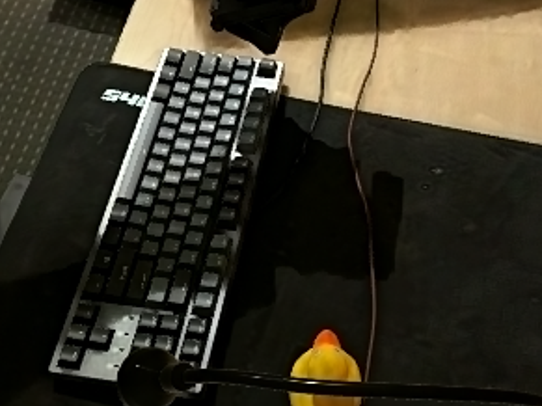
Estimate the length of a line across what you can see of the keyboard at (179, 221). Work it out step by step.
Actual span ≈ 13.5 cm
Endpoints: (108, 204), (243, 238)
Span in the image = sqrt((243 - 108)^2 + (238 - 204)^2) = 139 px
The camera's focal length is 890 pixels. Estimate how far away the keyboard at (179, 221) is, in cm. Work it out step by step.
Distance from the camera = focal length * actual span / span in the image = 890 * 13.5 / 139 = 86.4 cm
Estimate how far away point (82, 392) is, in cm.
75.7
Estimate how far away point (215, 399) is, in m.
0.765
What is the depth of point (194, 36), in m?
0.996
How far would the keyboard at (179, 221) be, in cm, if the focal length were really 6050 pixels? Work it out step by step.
Distance from the camera = focal length * actual span / span in the image = 6050 * 13.5 / 139 = 587.6 cm
